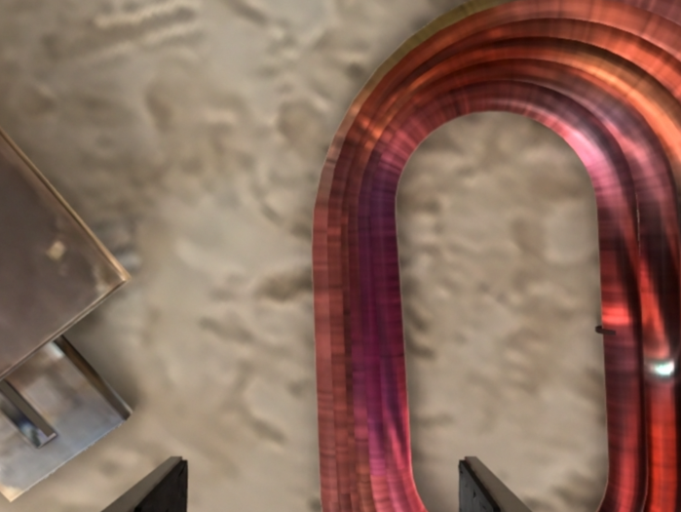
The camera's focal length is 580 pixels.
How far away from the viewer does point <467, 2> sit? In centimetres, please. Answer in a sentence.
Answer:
It's about 24 cm away.
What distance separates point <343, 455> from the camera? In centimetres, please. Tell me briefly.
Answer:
Approximately 25 cm.
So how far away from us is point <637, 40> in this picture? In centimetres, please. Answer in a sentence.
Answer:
The depth is 23 cm.
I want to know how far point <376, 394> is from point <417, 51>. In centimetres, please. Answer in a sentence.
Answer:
That's roughly 14 cm.
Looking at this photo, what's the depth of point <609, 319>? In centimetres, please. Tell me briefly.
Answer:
Somewhere near 23 cm.
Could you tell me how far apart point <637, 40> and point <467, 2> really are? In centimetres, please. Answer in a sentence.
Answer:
They're about 7 cm apart.
